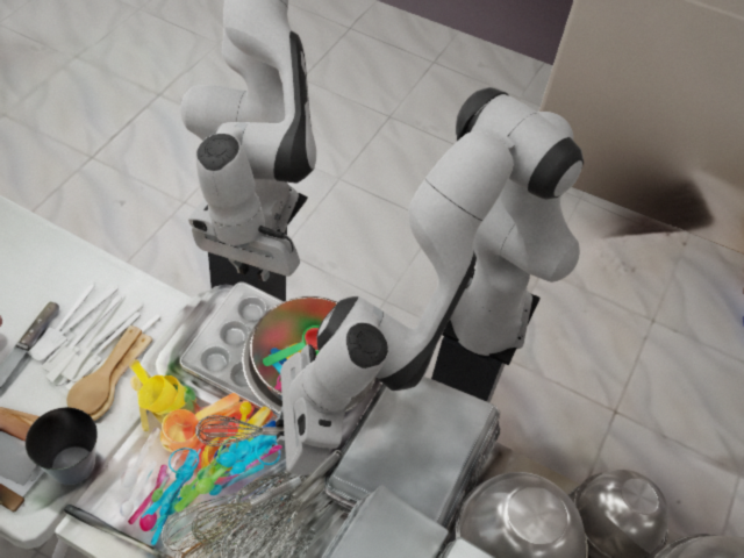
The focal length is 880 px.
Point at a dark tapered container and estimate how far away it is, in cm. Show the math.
Location: (59, 455)
Edge pixels: (39, 416), (92, 470)
Size in pixels = sqrt((92 - 39)**2 + (470 - 416)**2) = 76 px
Actual size ~ 14.1 cm
Distance from the camera = focal length * actual size / size in pixels = 880 * 14.1 / 76 = 163.3 cm
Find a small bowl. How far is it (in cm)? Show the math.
Location: (638, 496)
Edge pixels: (589, 476), (668, 533)
Size in pixels = sqrt((668 - 589)**2 + (533 - 476)**2) = 97 px
Actual size ~ 17.1 cm
Distance from the camera = focal length * actual size / size in pixels = 880 * 17.1 / 97 = 155.1 cm
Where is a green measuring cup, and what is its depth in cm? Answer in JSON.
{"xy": [298, 348], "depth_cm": 171.7}
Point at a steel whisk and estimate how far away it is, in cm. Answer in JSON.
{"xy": [276, 431], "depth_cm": 147.1}
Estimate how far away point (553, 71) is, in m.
2.956
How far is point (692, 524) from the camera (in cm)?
250.7
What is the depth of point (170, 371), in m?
1.765
